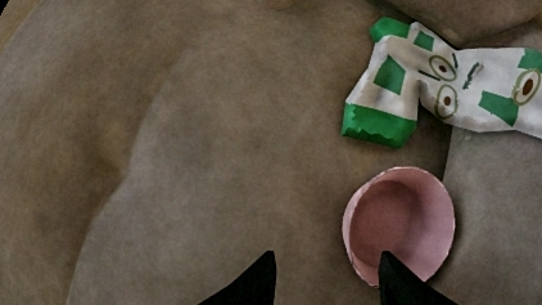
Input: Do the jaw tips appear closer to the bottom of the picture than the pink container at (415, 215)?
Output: yes
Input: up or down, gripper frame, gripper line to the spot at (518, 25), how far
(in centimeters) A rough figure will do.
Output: 18 up
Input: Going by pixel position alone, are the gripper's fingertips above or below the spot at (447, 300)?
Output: above
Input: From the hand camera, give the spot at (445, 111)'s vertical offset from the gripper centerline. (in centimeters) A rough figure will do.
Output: 5 up
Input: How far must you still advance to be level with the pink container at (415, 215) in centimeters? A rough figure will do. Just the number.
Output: 8
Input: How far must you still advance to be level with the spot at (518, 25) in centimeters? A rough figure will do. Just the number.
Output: 18
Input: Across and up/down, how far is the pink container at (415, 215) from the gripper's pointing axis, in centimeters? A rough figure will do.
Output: 7 right, then 3 down
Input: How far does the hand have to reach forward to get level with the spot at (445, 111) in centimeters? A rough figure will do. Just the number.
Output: 15
